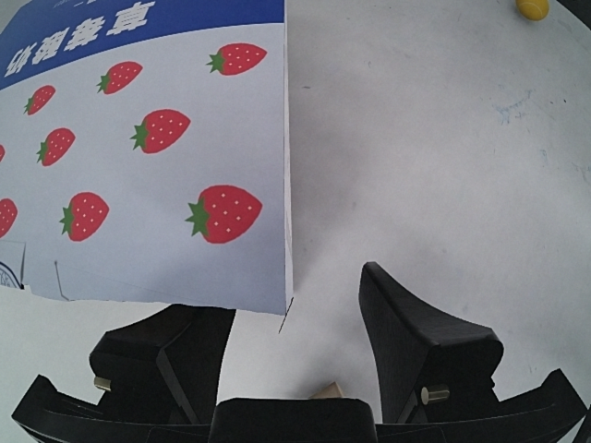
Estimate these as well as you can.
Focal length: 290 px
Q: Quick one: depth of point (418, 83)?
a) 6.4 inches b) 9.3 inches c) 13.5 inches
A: b) 9.3 inches
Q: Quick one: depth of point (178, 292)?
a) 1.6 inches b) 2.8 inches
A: b) 2.8 inches
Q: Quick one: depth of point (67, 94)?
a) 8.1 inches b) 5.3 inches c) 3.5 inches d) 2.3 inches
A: c) 3.5 inches
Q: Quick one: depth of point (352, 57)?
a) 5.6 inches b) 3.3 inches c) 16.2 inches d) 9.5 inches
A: d) 9.5 inches
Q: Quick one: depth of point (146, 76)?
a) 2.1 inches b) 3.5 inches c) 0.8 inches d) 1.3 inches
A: b) 3.5 inches
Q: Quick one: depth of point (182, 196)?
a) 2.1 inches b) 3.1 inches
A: b) 3.1 inches
